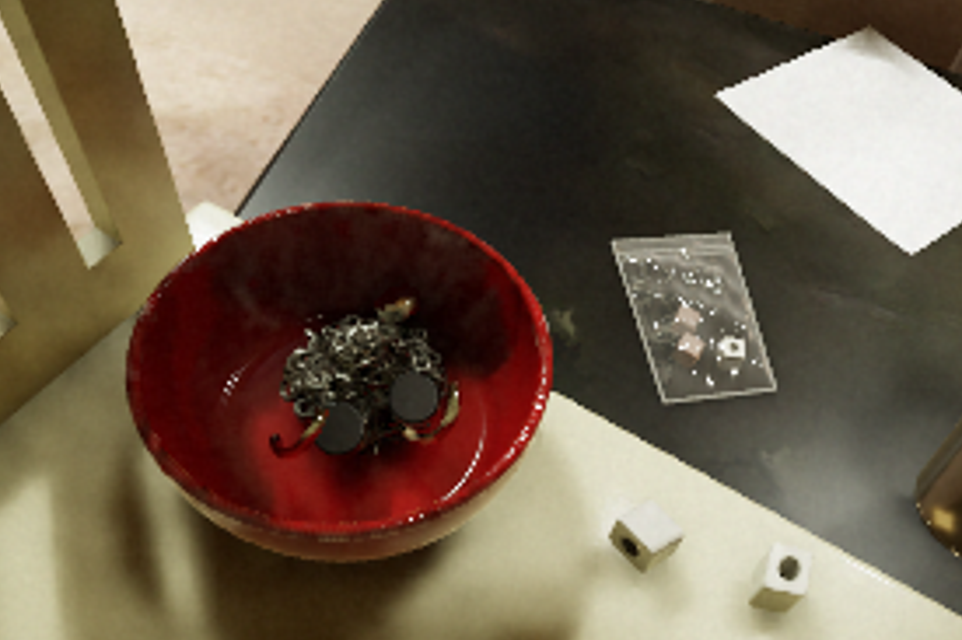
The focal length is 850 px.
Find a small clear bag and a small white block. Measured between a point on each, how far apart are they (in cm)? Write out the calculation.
Small clear bag: at (694, 271), depth ≈ 46.5 cm
Small white block: at (785, 592), depth ≈ 26.7 cm
Difference in the image plane ≈ 14.1 cm
Depth difference = 46.5 - 26.7 = 19.8 cm
Straight-line distance = √(difference in the image plane² + depth difference²) = √(14.1² + 19.8²) = 24.3 cm
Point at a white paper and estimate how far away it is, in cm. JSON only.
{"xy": [855, 92], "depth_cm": 59.4}
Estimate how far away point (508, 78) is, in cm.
55.5
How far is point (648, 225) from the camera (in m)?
0.501
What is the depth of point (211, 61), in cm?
120.2
